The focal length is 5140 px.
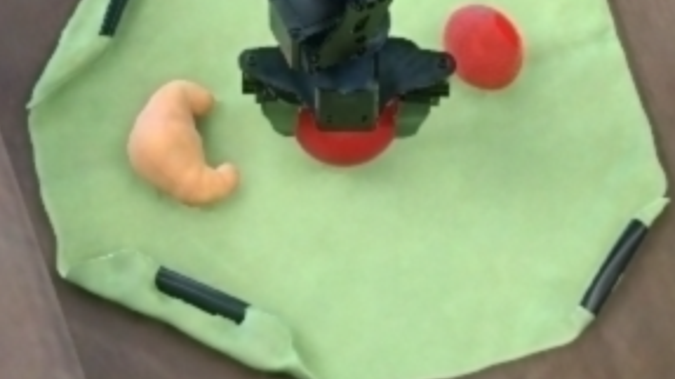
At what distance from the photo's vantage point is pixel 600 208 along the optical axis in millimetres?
2474

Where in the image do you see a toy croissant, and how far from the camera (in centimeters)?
(177, 173), 246.0 centimeters

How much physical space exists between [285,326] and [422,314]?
0.067 meters

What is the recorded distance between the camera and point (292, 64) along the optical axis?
235.7cm

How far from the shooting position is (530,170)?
8.144 ft

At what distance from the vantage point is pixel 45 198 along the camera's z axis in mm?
2476

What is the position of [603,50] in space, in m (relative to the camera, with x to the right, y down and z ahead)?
(0.130, -0.068, 2.508)

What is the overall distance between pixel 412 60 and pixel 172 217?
148 mm

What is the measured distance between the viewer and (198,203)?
8.093 feet

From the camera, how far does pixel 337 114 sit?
2.383m

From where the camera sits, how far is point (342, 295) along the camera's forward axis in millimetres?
2455

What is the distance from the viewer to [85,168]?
2.484 metres

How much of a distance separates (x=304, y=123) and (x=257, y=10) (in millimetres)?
91

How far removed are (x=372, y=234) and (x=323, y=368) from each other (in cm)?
7.3

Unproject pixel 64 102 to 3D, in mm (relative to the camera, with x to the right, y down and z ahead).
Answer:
(-133, -42, 2498)
